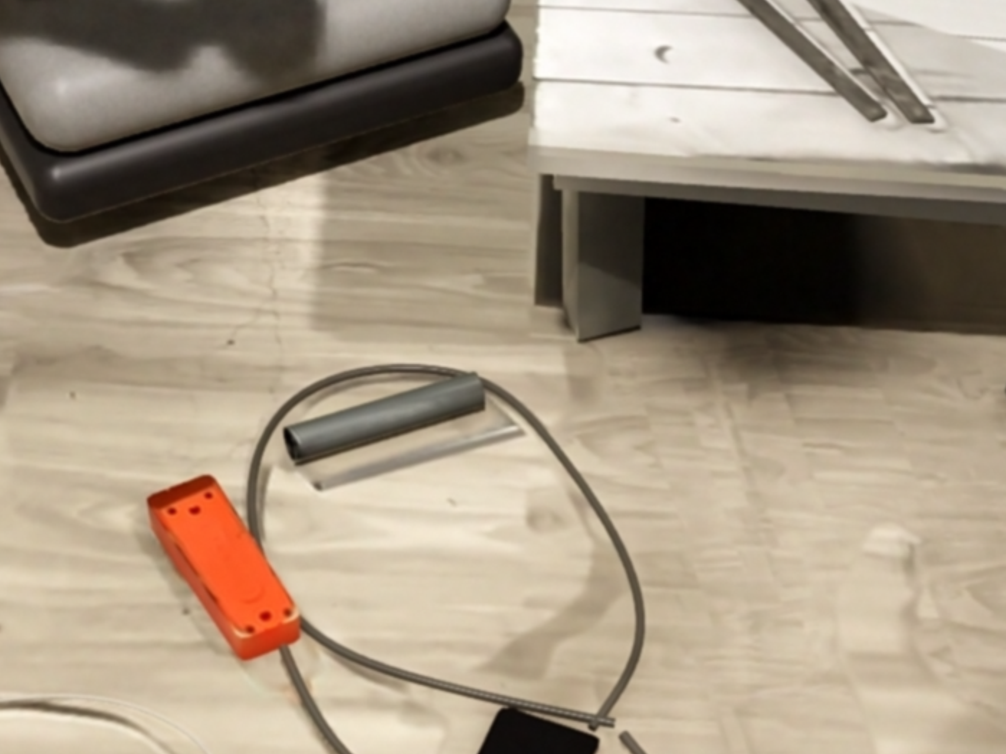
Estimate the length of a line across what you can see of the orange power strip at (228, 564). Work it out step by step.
Actual size ≈ 6.3 cm
Endpoints: (191, 588), (257, 546)
Size in pixels = √((257 - 191)² + (588 - 546)²) = 78 px
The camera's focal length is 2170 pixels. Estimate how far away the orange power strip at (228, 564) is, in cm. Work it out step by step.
Depth = focal length · actual size / size in pixels = 2170 · 6.3 / 78 = 175.3 cm
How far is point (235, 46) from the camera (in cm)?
191.8
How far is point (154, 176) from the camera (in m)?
1.95
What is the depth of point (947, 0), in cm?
188.4
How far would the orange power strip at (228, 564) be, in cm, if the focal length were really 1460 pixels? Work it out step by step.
Depth = focal length · actual size / size in pixels = 1460 · 6.3 / 78 = 117.9 cm
